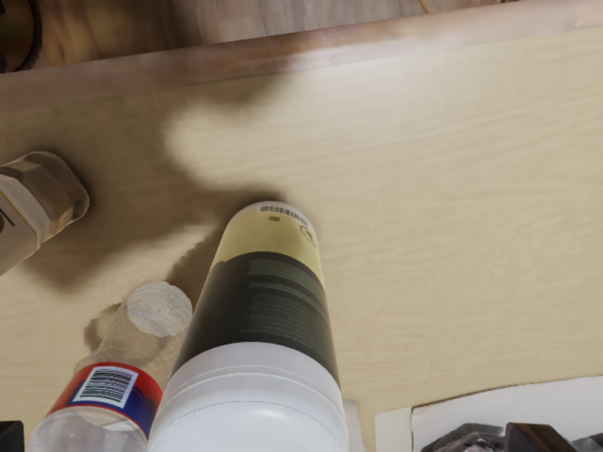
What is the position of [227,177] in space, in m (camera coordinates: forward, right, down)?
(0.323, -0.063, -0.041)

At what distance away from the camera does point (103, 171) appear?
12.45 inches

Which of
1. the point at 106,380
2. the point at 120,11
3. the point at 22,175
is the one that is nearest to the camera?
the point at 106,380

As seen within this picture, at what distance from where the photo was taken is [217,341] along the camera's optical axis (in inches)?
6.51

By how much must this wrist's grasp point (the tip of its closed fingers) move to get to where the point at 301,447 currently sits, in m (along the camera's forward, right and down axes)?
(0.060, 0.007, 0.039)

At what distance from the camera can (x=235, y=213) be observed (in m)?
0.336

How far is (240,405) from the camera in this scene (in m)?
0.136

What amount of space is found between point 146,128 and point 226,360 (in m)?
0.221

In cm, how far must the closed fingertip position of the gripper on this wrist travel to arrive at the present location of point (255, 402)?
5.9

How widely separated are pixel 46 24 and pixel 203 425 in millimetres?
1138

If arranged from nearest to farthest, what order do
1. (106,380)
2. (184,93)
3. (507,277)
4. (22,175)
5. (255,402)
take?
(255,402) < (106,380) < (22,175) < (184,93) < (507,277)

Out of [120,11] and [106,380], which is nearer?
[106,380]

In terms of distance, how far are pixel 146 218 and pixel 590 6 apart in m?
0.390

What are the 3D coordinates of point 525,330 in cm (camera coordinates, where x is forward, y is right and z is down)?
(40.2, 23.6, 11.1)

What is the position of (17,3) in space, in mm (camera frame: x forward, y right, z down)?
(840, -625, -491)

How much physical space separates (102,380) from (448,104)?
32.0 cm

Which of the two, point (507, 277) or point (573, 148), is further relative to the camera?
point (507, 277)

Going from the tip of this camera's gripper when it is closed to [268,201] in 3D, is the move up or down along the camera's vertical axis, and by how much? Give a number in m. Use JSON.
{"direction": "up", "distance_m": 0.066}

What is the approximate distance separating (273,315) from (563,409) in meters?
0.452

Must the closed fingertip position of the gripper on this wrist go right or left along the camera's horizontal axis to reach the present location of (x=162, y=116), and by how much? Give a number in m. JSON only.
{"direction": "left", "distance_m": 0.103}

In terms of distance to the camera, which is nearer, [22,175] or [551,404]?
[22,175]

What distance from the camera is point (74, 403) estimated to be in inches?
8.79

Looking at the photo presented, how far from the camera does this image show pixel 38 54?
0.955 metres

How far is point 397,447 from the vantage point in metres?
0.460

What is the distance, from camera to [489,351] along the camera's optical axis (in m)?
0.411

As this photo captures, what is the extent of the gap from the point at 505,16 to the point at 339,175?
0.171m

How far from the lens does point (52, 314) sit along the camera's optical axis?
14.47 inches
